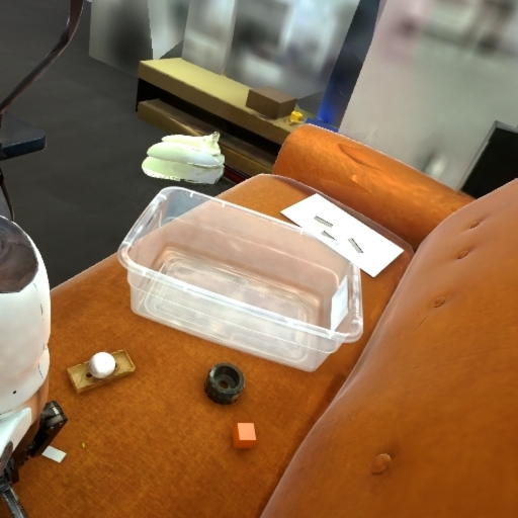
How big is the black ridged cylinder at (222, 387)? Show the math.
Actual size ≈ 6.4 cm
Edges: (216, 403), (232, 364)
Size in pixels = √((232 - 216)² + (403 - 364)²) = 42 px
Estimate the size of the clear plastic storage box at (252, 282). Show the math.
Actual size ≈ 40.2 cm
Edges: (123, 239), (362, 319)
Size in pixels = √((362 - 123)² + (319 - 239)²) = 252 px
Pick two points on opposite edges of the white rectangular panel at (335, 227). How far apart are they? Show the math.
Actual size ≈ 29.6 cm
Edges: (299, 202), (388, 264)
Size in pixels = √((388 - 299)² + (264 - 202)²) = 108 px
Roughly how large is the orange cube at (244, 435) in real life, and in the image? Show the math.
Actual size ≈ 3.4 cm
Edges: (232, 435), (255, 435)
Size in pixels = 255 - 232 = 23 px
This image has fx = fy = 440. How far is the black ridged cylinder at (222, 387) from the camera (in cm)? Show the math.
Depth = focal length · actual size / size in pixels = 440 · 6.4 / 42 = 67.0 cm
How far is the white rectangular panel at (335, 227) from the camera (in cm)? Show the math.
Depth = focal length · actual size / size in pixels = 440 · 29.6 / 108 = 120.6 cm
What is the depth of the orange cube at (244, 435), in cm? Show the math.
Depth = focal length · actual size / size in pixels = 440 · 3.4 / 23 = 65.0 cm
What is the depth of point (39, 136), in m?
0.576
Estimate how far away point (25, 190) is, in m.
1.740
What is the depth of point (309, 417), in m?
0.722
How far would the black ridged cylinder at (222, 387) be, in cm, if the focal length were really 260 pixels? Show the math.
Depth = focal length · actual size / size in pixels = 260 · 6.4 / 42 = 39.6 cm
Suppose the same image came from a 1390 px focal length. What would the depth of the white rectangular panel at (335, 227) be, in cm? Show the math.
Depth = focal length · actual size / size in pixels = 1390 · 29.6 / 108 = 381.0 cm
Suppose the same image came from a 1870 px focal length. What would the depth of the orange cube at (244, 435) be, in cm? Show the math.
Depth = focal length · actual size / size in pixels = 1870 · 3.4 / 23 = 276.4 cm
